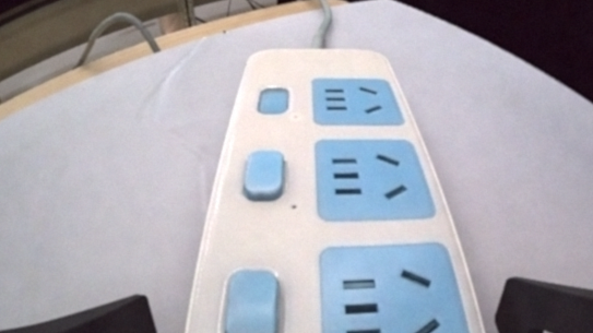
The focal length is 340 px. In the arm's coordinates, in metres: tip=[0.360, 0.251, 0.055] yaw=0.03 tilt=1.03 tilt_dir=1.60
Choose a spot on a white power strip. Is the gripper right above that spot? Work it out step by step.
White power strip: at (356, 219)
Going straight down, the gripper lands at: (330, 326)
Gap right in the picture ≈ 0.008 m
Gap up in the picture ≈ 0.027 m
Picture right, in the arm's axes = (cos(yaw), sin(yaw)) = (cos(0.03), sin(0.03)) = (1.000, 0.030)
Picture up, in the arm's axes = (-sin(yaw), cos(yaw)) = (-0.030, 1.000)
Move = gap right × picture right + gap up × picture up = 0.008 × (1.000, 0.030) + 0.027 × (-0.030, 1.000) = (0.007, 0.027) m
Goal = tip + move = (0.360, 0.251) + (0.007, 0.027) = (0.367, 0.278) m
Distance to move = √(0.007² + 0.027²) = 0.028 m
Lined up (within 0.02 m)? 0.028 ≥ 0.02, so no
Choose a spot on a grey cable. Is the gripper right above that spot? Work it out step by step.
Grey cable: at (87, 48)
Going straight down, the gripper lands at: (330, 326)
Gap right in the picture ≈ -0.224 m
Gap up in the picture ≈ 0.253 m
Picture right, in the arm's axes = (cos(yaw), sin(yaw)) = (cos(0.03), sin(0.03)) = (1.000, 0.030)
Picture up, in the arm's axes = (-sin(yaw), cos(yaw)) = (-0.030, 1.000)
Move = gap right × picture right + gap up × picture up = -0.224 × (1.000, 0.030) + 0.253 × (-0.030, 1.000) = (-0.232, 0.246) m
Goal = tip + move = (0.360, 0.251) + (-0.232, 0.246) = (0.128, 0.497) m
Distance to move = √((-0.232)² + 0.246²) = 0.338 m
Lined up (within 0.02 m)? 0.338 ≥ 0.02, so no
